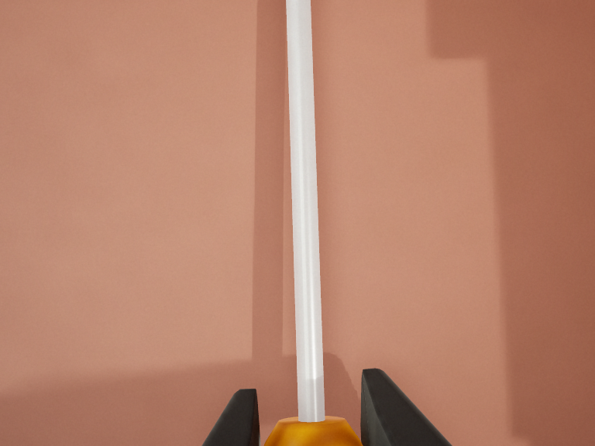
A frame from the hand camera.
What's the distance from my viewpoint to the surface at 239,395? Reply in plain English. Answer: From the lens, the surface at 239,395 is about 106 mm away.
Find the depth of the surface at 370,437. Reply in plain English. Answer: The camera is separated from the surface at 370,437 by 99 mm.
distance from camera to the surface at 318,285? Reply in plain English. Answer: Looking through the camera, the surface at 318,285 is about 108 mm away.
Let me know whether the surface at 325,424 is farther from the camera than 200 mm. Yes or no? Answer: no
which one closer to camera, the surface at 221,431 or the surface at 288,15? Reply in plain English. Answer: Comparing the surface at 221,431 and the surface at 288,15, the smaller distance from the camera belongs to the surface at 221,431.
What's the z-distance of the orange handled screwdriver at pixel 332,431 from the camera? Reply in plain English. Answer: By my estimate, the orange handled screwdriver at pixel 332,431 is 101 mm from the camera.
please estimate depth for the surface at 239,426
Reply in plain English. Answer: The surface at 239,426 is at a depth of 95 mm.
